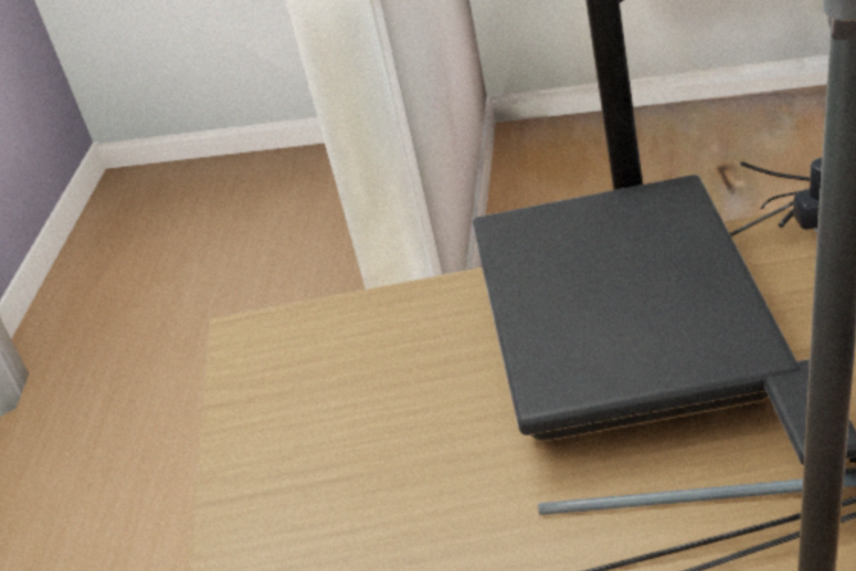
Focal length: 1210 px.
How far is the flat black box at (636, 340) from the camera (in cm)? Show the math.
Real span ≈ 28.8 cm
Edge pixels: (505, 367), (773, 314)
Span in the image = √((773 - 505)² + (367 - 314)²) = 273 px
Depth = focal length × real span / span in the image = 1210 × 28.8 / 273 = 127.6 cm
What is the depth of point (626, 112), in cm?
144.8
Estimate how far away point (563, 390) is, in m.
1.246
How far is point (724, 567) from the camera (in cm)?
114.4
